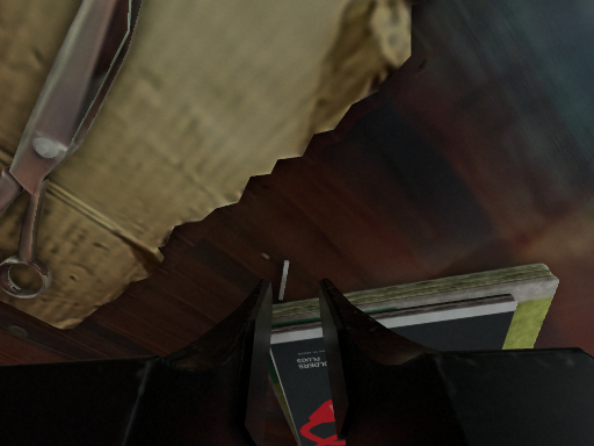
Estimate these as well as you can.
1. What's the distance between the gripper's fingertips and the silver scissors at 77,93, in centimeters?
About 11.2 cm from the silver scissors at 77,93.
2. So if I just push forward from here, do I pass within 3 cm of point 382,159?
nope
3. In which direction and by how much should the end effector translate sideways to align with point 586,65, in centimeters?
Close to 11.6 cm right.
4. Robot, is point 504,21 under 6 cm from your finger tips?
nope
